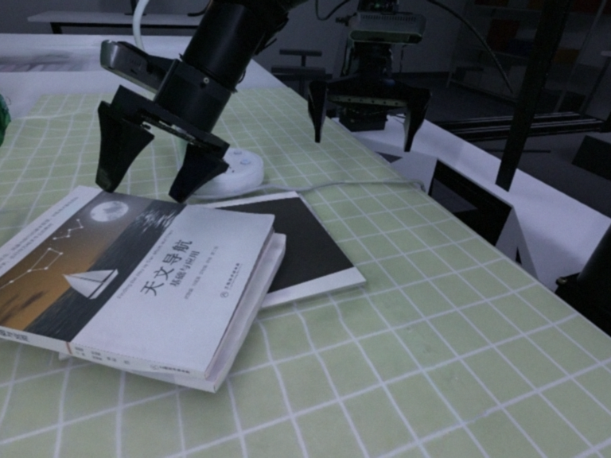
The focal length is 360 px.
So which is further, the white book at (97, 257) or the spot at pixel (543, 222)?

The spot at pixel (543, 222), it's more distant.

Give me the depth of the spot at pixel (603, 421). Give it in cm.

27.7 centimetres, roughly.

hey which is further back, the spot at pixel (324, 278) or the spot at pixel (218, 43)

The spot at pixel (324, 278), it's more distant.

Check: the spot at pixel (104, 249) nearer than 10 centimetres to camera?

nope

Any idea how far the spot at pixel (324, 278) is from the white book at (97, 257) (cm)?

approx 22.1 centimetres

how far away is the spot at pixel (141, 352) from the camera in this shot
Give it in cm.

25.3 centimetres, roughly.

